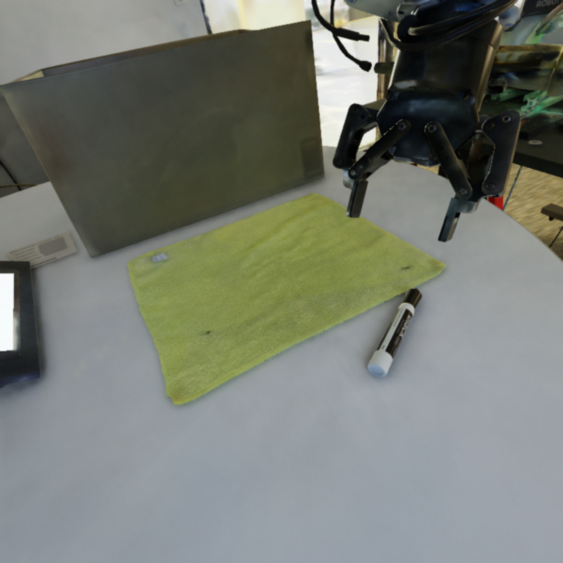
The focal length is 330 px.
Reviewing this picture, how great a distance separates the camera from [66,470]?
0.298 metres

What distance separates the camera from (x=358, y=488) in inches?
9.91

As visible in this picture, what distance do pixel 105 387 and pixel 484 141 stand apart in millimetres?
699

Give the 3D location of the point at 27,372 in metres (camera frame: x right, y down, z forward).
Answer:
(-0.284, 0.102, 0.374)

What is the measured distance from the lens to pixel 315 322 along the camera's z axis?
383 mm

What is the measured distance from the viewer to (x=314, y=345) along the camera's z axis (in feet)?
1.190

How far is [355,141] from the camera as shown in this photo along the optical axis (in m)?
0.328

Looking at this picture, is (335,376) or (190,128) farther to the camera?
(190,128)

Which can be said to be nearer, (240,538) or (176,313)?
(240,538)

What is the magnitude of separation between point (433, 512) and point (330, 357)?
0.152 metres

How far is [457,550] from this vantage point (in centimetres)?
21.6

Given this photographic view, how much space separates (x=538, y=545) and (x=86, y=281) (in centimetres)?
59.6

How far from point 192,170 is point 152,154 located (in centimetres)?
6.9

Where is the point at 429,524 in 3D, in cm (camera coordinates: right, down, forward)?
(10.1, 16.6, 22.9)

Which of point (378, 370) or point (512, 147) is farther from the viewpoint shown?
point (378, 370)

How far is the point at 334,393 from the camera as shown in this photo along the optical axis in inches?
12.42

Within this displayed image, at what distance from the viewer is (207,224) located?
2.031ft
